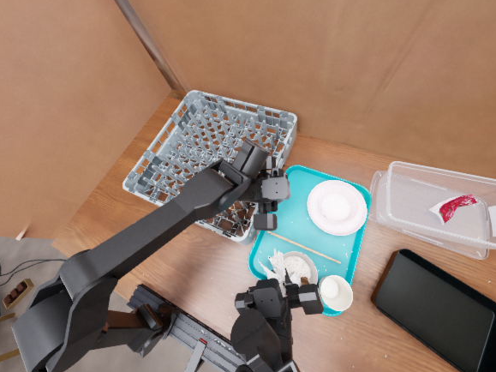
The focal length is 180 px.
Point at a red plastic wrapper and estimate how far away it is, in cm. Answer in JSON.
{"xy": [448, 207], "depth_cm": 54.5}
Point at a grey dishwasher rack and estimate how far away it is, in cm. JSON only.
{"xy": [194, 99], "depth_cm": 79.7}
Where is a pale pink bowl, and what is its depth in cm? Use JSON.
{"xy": [337, 201], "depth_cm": 60.3}
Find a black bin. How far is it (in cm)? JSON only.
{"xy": [420, 303], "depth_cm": 48.0}
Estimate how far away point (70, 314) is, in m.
0.183
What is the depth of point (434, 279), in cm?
49.6
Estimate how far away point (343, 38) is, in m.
0.392
